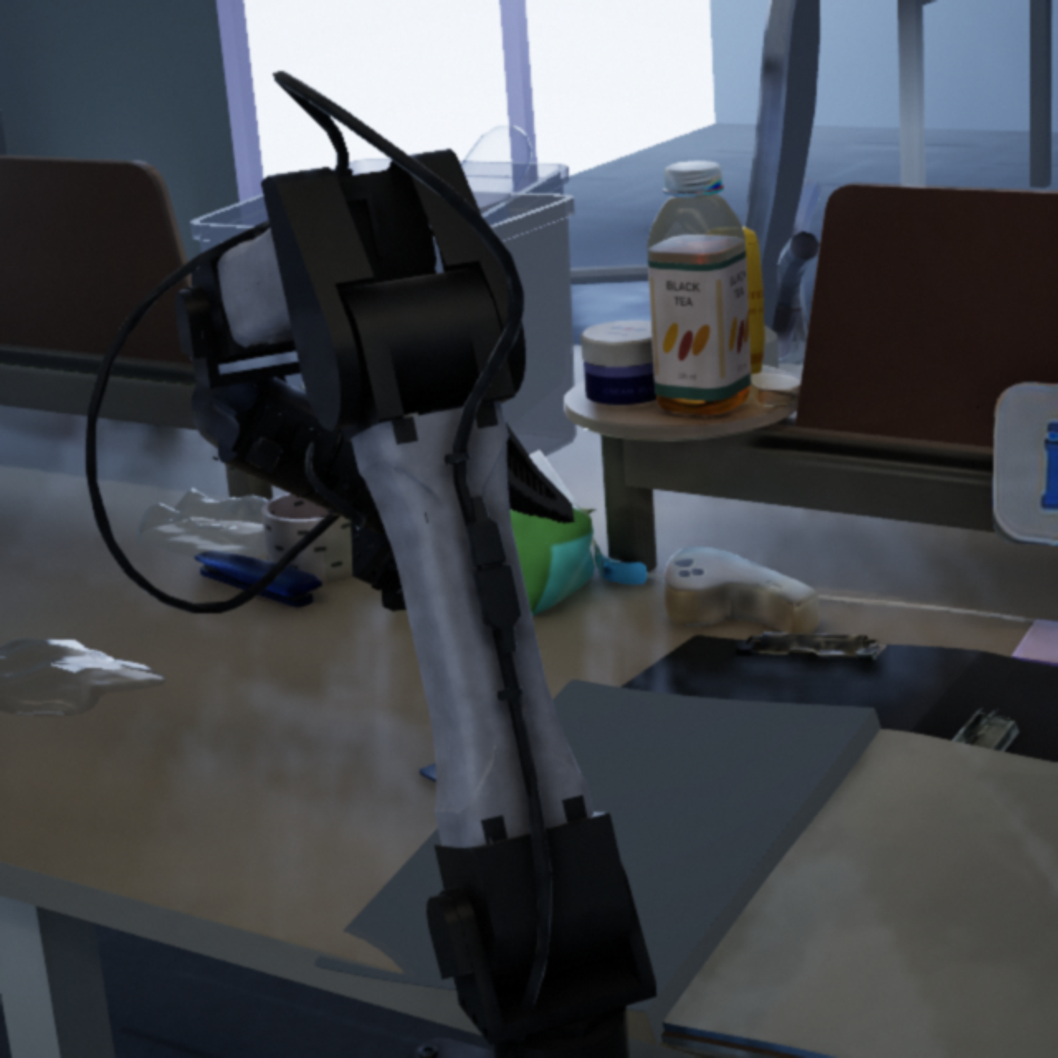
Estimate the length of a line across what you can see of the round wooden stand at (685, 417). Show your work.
True size: about 16.0 cm
Edges: (563, 405), (768, 426)
Size in the image = sqrt((768 - 563)^2 + (426 - 405)^2) = 206 px
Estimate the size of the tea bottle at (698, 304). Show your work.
True size: about 16.0 cm
Edges: (694, 196), (704, 416)
Size in the image = sqrt((704 - 694)^2 + (416 - 196)^2) = 220 px
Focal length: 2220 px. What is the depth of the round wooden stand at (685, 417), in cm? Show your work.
Depth = focal length * true size / size in the image = 2220 * 16.0 / 206 = 172.4 cm
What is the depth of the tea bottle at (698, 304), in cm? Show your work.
Depth = focal length * true size / size in the image = 2220 * 16.0 / 220 = 161.5 cm
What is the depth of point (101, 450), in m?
2.198
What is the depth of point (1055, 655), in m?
1.533
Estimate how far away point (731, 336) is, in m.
1.612
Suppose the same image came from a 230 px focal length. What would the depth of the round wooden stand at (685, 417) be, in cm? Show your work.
Depth = focal length * true size / size in the image = 230 * 16.0 / 206 = 17.9 cm
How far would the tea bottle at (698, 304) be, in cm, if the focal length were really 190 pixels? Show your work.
Depth = focal length * true size / size in the image = 190 * 16.0 / 220 = 13.8 cm
